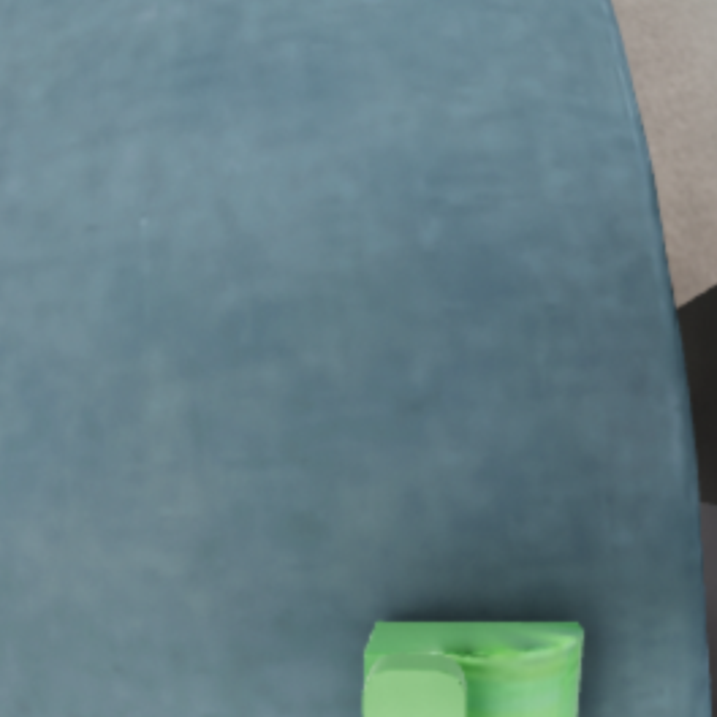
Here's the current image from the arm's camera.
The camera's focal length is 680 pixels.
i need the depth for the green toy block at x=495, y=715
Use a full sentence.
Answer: The distance between the lens and the green toy block at x=495, y=715 is 16.5 centimeters.
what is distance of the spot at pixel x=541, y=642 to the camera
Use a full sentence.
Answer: Judging by eye, the spot at pixel x=541, y=642 is 17.3 centimeters from the camera.
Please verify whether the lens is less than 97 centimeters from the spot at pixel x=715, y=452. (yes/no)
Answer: Yes
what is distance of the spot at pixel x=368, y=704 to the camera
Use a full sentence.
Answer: The distance from the camera to the spot at pixel x=368, y=704 comes out to 15.6 centimeters.
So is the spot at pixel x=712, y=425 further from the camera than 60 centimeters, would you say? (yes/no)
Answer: No
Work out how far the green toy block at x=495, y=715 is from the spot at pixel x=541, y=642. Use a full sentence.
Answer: A string stretched from the green toy block at x=495, y=715 to the spot at pixel x=541, y=642 would measure 2.5 centimeters.
